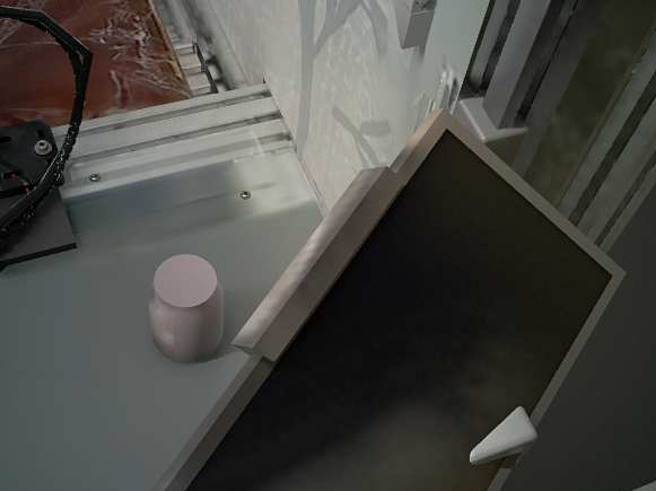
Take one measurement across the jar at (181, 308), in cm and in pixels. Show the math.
True size ≈ 5.8 cm
Endpoints: (149, 308), (223, 308)
Apparent size = 223 - 149 = 74 px
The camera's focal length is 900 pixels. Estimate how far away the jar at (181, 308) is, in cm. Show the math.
Depth = focal length · true size / apparent size = 900 · 5.8 / 74 = 70.5 cm
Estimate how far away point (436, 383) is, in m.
0.376
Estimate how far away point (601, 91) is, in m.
0.636
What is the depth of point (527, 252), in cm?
40.3
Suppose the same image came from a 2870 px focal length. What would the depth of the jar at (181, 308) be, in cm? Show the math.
Depth = focal length · true size / apparent size = 2870 · 5.8 / 74 = 224.9 cm
